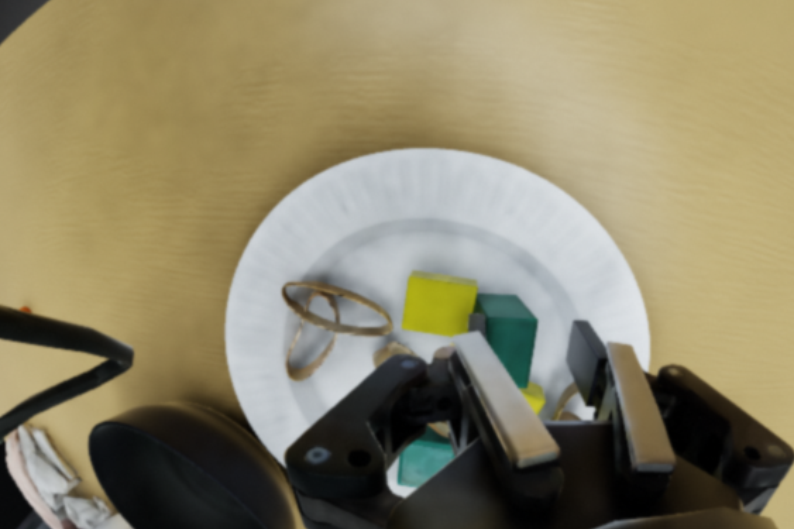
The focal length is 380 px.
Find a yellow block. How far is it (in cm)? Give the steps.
Location: (443, 302)
Edge pixels: (405, 299), (473, 309)
Span in the image = sqrt((473 - 405)^2 + (309 - 299)^2) = 69 px
True span ≈ 3.2 cm
Distance = focal length * true span / span in the image = 380 * 3.2 / 69 = 17.6 cm
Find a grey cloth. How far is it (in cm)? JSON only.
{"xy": [62, 476], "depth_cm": 26.8}
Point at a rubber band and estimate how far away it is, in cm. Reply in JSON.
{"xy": [318, 287], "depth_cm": 17.5}
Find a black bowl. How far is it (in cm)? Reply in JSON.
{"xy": [215, 500], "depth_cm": 25.5}
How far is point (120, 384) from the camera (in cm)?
22.9
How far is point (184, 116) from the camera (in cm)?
16.0
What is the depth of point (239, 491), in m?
0.167
